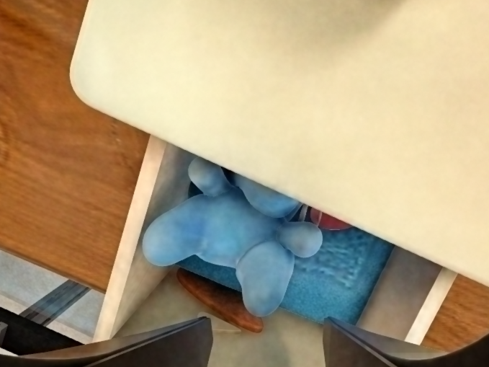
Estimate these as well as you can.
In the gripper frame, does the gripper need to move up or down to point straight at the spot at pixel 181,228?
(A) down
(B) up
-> (B)
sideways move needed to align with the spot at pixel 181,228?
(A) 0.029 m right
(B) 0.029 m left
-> (B)
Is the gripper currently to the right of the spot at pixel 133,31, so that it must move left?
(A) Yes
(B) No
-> (A)
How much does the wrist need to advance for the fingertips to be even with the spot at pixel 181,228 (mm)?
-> 9 mm
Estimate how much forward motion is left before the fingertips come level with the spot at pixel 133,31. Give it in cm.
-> 0.7 cm
